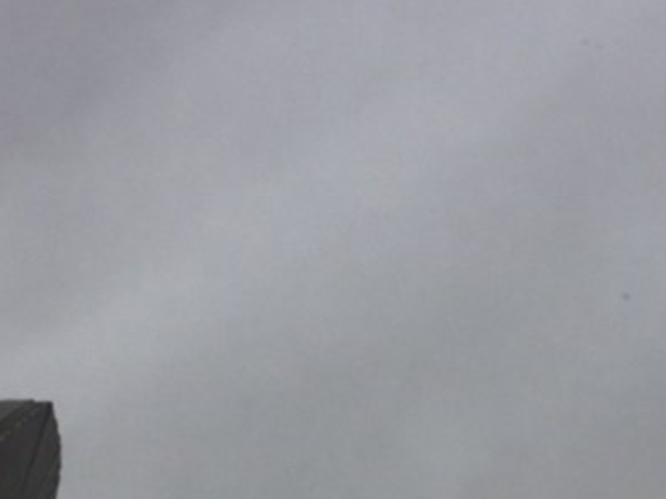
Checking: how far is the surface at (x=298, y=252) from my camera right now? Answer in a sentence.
In this image, the depth of the surface at (x=298, y=252) is roughly 302mm.

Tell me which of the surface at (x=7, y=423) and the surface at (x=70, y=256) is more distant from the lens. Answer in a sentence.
Between the surface at (x=70, y=256) and the surface at (x=7, y=423), the one that lies farther from the camera is the surface at (x=70, y=256).

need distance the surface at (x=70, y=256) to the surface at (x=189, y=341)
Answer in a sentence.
From the surface at (x=70, y=256) to the surface at (x=189, y=341) it is 35mm.

